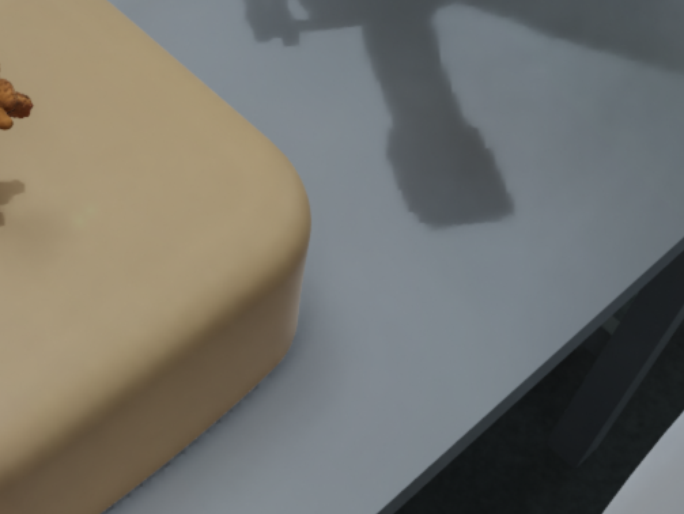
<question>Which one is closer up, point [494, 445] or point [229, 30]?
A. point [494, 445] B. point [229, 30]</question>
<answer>B</answer>
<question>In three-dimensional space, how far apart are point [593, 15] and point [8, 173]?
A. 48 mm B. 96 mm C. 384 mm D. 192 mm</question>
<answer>C</answer>
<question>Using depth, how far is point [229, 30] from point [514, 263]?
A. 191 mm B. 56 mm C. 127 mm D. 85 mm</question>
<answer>A</answer>
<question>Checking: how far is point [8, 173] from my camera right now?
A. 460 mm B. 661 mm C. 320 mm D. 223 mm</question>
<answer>B</answer>
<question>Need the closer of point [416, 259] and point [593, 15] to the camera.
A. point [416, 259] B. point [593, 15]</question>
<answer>A</answer>
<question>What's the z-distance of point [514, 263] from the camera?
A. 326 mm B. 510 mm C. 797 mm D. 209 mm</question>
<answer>C</answer>
